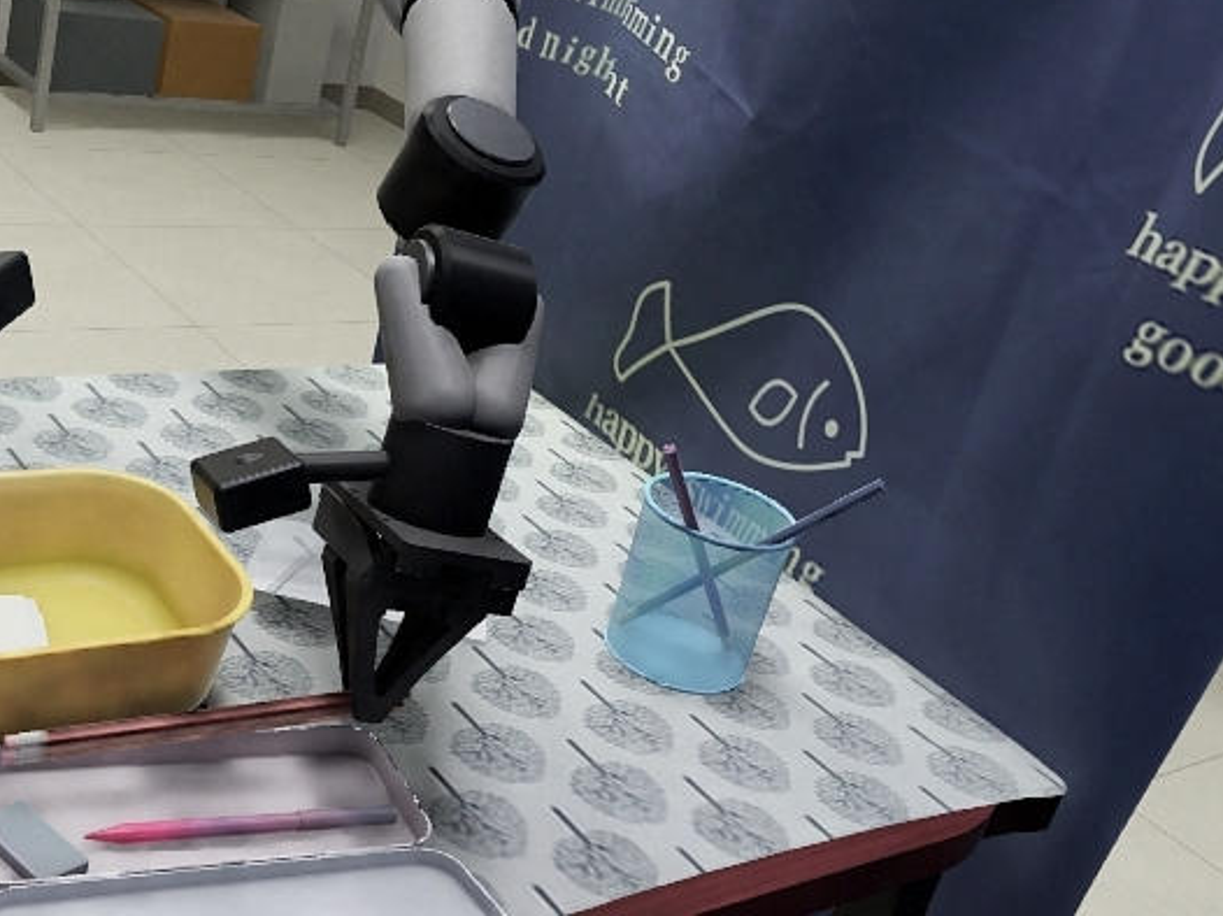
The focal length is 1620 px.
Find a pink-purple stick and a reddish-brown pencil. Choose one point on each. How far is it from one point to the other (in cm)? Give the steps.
Pink-purple stick: pixel (284, 821), depth ≈ 71.9 cm
Reddish-brown pencil: pixel (245, 710), depth ≈ 72.8 cm
Difference in the image plane ≈ 5.1 cm
Depth difference = 72.8 − 71.9 = 0.9 cm
Straight-line distance = √(difference in the image plane² + depth difference²) = √(5.1² + 0.9²) = 5.2 cm
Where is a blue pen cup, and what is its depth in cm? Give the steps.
Position in the image: (673, 598)
Edge pixels: (663, 687), (731, 481)
Apparent span = √((731 − 663)² + (687 − 481)²) = 217 px
True span ≈ 13.0 cm
Depth = focal length × true span ÷ apparent span = 1620 × 13.0 ÷ 217 = 97.1 cm
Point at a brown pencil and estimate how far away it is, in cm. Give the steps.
Position in the image: (17, 754)
Edge pixels: (0, 759), (351, 713)
Apparent span = √((351 − 0)² + (759 − 713)²) = 354 px
True span ≈ 15.9 cm
Depth = focal length × true span ÷ apparent span = 1620 × 15.9 ÷ 354 = 72.8 cm
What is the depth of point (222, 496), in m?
0.674
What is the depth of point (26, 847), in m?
0.668
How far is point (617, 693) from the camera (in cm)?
90.0
